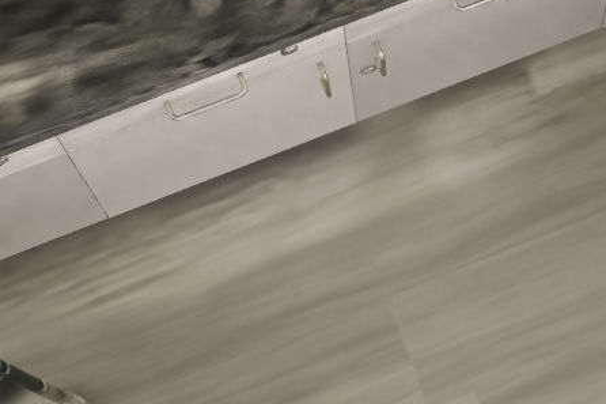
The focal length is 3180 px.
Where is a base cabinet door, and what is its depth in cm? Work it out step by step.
Location: (189, 162)
Edges: (88, 184), (350, 83)
Apparent size = √((350 − 88)² + (184 − 83)²) = 281 px
Physical size ≈ 39.5 cm
Depth = focal length × physical size / apparent size = 3180 × 39.5 / 281 = 447.0 cm
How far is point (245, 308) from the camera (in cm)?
486.1
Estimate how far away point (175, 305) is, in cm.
485.9
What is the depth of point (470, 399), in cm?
484.1
